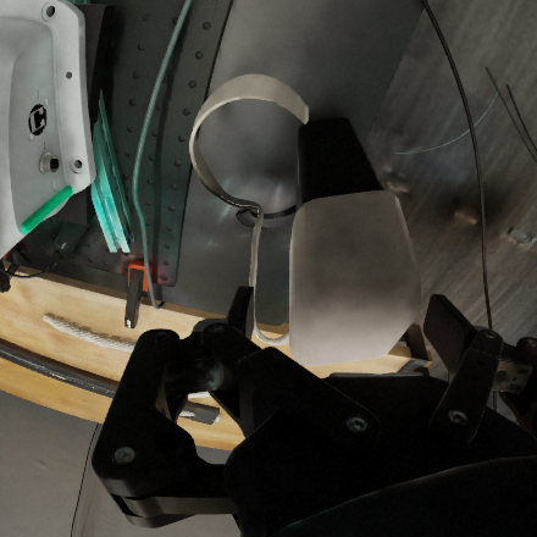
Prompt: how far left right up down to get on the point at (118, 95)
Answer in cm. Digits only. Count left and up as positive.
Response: 17.2, 13.0

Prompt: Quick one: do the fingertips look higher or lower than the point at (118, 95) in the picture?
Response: lower

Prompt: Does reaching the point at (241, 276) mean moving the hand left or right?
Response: left

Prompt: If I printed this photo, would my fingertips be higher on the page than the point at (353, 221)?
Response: no

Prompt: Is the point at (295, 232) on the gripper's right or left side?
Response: left

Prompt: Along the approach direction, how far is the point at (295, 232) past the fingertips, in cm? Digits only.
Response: 0.7

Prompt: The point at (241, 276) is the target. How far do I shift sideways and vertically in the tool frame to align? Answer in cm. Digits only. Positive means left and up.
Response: 8.2, -7.7

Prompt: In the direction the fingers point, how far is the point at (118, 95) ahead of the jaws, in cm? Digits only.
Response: 12.8

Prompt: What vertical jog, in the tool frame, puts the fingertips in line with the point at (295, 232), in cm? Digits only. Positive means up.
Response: 3.1

